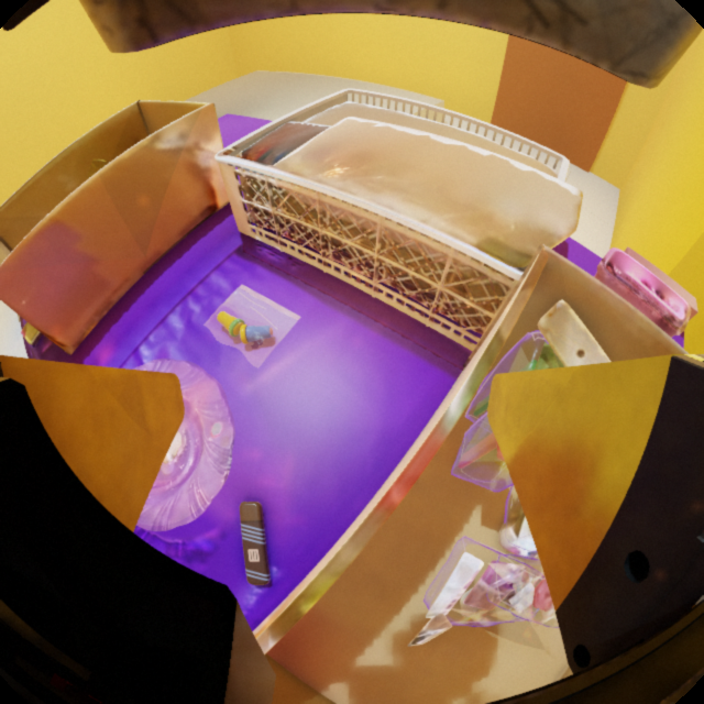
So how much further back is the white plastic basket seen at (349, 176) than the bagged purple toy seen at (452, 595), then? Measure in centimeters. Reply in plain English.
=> The gap is 10.1 cm.
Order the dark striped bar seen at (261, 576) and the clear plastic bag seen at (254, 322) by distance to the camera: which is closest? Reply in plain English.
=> The dark striped bar is nearer the lens.
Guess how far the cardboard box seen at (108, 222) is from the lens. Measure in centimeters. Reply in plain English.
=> Close to 33.4 cm.
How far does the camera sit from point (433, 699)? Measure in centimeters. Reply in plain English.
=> Maybe 18.0 cm.
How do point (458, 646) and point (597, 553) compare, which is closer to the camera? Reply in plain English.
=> The nearer one is point (597, 553).
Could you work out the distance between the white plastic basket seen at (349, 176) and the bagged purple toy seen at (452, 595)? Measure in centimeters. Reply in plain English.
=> Looks like 38.0 cm.
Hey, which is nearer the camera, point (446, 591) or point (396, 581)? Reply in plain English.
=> Pretty sure it's point (446, 591).
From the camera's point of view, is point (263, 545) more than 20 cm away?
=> yes
